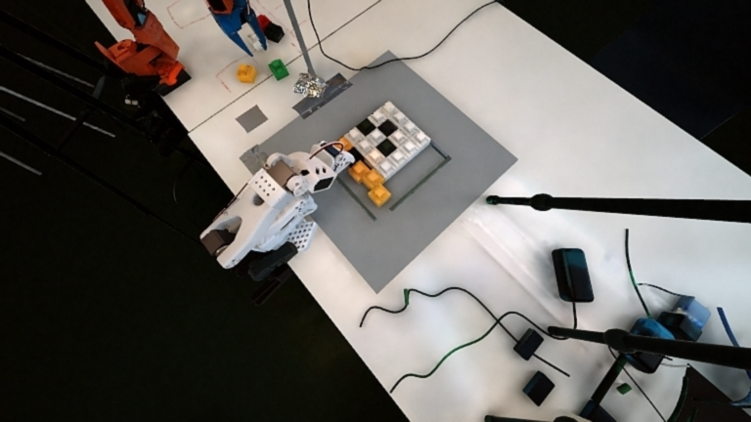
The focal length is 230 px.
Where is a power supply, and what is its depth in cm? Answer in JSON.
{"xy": [574, 283], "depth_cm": 39.2}
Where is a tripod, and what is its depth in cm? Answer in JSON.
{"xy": [662, 206], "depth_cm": 20.0}
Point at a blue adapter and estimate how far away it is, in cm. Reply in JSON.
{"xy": [687, 310], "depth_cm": 39.0}
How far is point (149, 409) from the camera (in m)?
1.03
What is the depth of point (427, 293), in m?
0.42
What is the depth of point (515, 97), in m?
0.53
